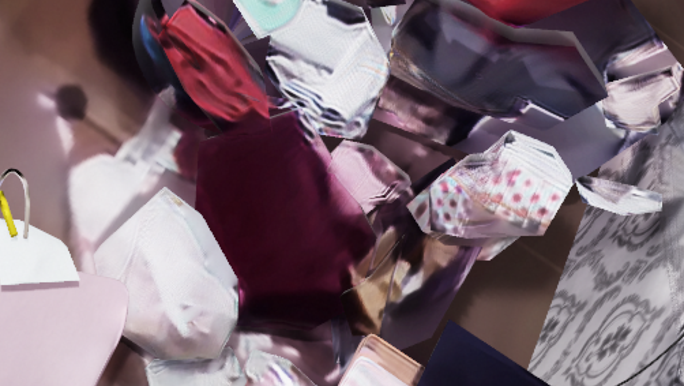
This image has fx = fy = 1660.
1. Find out if point 440,343 is farther than 3.6 metres from the camera
no
2. Find out if point 380,374 is farther than 6 metres from the camera
no
3. Find out if point 463,349 is farther than 1 metre from the camera
yes
4. Find out if point 532,377 is farther than 2 metres from the camera
yes
5. Find out if point 489,373 is farther than 5 metres from the camera
no
6. Find out if point 356,370 is farther than 1.2 metres from the camera
yes
